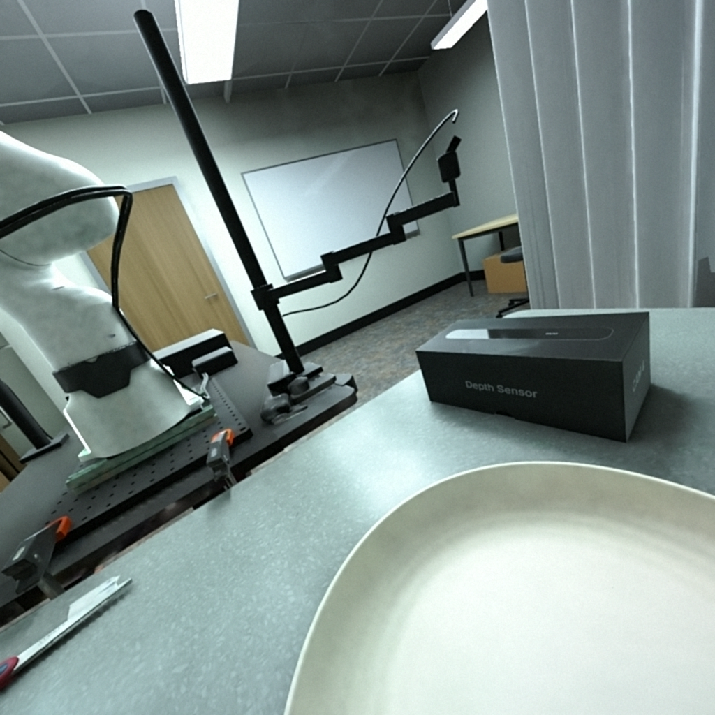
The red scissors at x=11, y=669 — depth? ~23.2 cm.
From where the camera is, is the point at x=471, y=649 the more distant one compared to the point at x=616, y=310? No.
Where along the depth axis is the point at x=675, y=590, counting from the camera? ~15.1 cm.
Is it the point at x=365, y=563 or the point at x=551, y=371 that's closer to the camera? The point at x=365, y=563.
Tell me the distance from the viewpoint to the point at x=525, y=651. ~14.9 cm.
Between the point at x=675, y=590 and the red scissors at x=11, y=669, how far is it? ~45.0 cm.
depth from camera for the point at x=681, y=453 ~22.3 cm.
